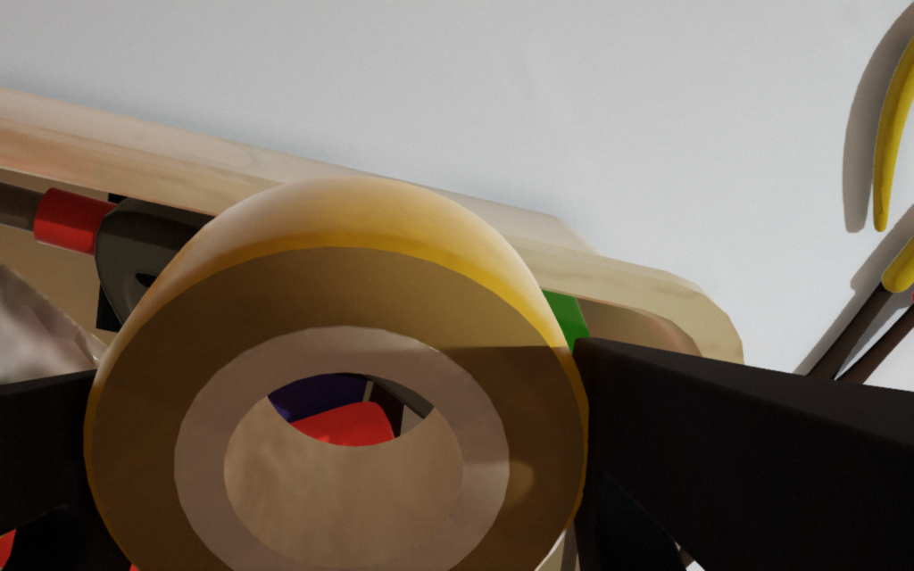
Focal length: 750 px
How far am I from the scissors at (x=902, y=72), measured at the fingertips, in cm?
19.3cm

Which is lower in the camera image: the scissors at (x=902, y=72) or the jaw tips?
the jaw tips

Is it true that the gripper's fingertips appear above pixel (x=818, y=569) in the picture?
yes

